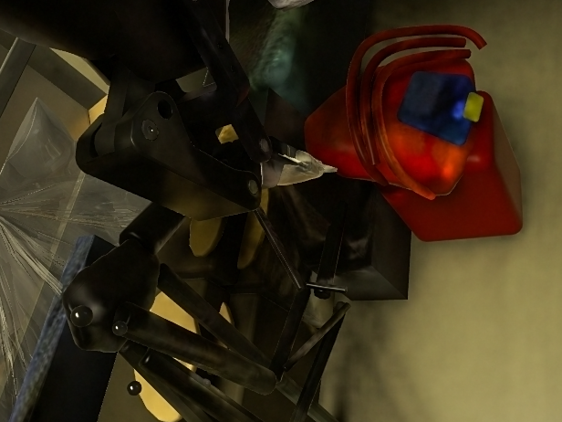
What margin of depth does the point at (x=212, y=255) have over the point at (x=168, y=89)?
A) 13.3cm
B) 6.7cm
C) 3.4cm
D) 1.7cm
A)

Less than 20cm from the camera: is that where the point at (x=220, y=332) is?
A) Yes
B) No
B)

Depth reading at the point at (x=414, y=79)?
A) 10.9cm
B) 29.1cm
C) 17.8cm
B)

